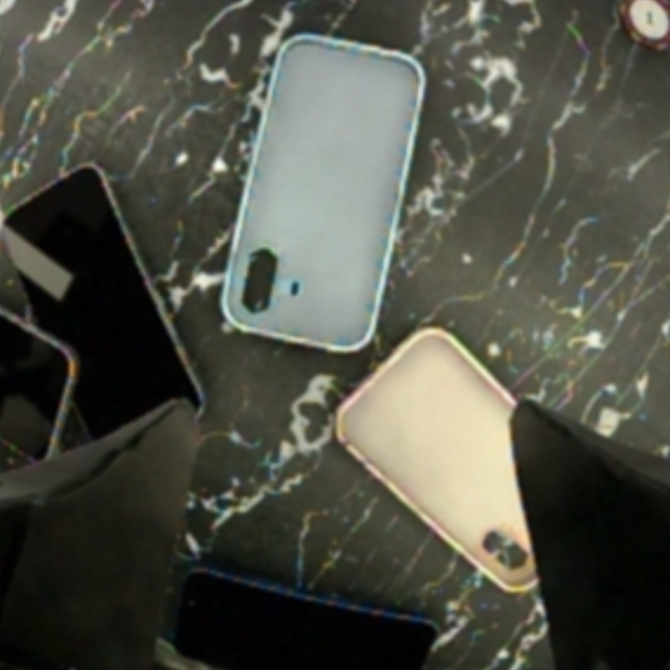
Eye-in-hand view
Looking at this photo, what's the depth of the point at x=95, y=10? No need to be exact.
Looks like 27 cm.
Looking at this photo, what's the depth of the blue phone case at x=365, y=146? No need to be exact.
Looks like 27 cm.
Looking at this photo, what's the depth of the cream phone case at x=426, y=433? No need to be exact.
Looks like 29 cm.
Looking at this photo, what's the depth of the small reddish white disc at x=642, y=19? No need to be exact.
Looks like 26 cm.
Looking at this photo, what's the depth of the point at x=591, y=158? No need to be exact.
Looks like 28 cm.
